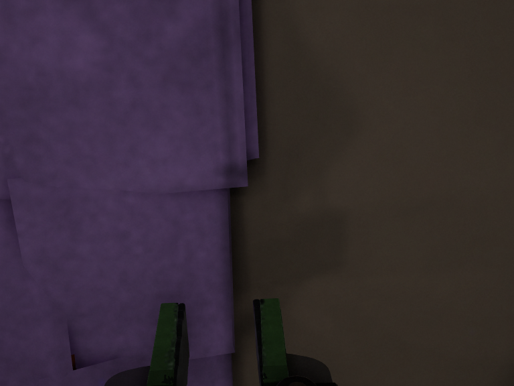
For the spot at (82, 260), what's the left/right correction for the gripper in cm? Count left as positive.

5.0

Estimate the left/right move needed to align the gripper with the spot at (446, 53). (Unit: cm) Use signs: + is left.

-8.5

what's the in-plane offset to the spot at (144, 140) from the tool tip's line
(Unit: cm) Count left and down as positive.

2.4, -6.2

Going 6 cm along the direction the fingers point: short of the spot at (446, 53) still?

No

